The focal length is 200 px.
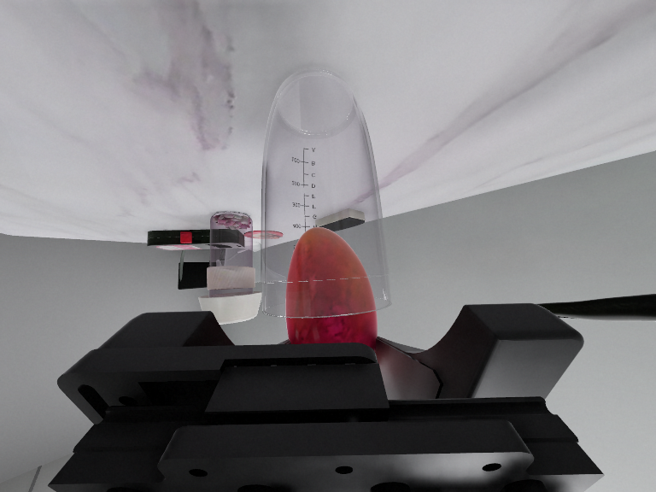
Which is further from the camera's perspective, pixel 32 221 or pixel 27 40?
pixel 32 221

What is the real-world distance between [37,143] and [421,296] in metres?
1.26

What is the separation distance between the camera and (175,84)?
13.9 cm

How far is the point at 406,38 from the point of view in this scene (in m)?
0.12

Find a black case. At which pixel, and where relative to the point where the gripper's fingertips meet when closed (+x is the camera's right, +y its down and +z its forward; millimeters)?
(171, 243), offset (-390, -79, 350)

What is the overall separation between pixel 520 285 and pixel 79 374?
46.27 inches

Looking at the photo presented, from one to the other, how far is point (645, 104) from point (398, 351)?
12.66 inches

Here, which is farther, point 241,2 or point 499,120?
point 499,120

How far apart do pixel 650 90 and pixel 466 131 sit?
0.13m

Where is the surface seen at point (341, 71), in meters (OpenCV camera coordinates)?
(0.009, -0.117, 0.137)

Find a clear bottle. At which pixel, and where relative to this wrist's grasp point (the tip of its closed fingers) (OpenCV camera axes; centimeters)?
(229,250), offset (-18.9, -6.3, 22.9)

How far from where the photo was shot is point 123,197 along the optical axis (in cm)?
30.9

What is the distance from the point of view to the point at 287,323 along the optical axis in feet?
0.43

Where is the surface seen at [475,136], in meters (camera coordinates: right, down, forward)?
(0.155, -0.115, 0.215)

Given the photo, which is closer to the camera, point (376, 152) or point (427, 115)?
point (427, 115)

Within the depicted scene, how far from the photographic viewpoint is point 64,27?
105 mm

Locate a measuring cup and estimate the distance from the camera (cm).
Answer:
[336, 156], 11.4 cm

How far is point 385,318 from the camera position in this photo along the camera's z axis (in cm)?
124.7

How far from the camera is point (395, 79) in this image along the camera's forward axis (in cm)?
14.6

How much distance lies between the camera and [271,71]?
0.440ft

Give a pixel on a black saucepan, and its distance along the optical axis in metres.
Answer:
(616, 305), 0.131 metres
